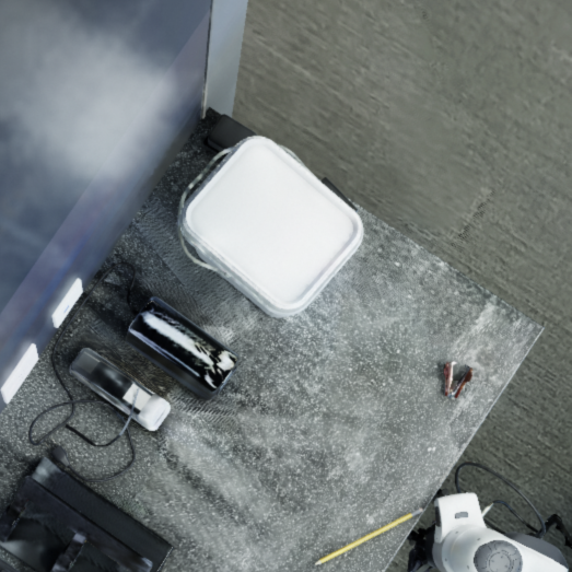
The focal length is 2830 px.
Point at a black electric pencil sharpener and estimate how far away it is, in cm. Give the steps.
Pixel: (158, 334)
Edges: (136, 316), (227, 382)
Span in pixels = sqrt((227 - 136)^2 + (382 - 316)^2) = 112 px
Physical span ≈ 17.1 cm
Distance from the camera = focal length * physical span / span in pixels = 2830 * 17.1 / 112 = 432.1 cm
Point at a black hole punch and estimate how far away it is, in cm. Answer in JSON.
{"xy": [82, 555], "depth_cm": 433.2}
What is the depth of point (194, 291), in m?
4.414
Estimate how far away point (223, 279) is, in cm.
441.7
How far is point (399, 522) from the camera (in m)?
4.353
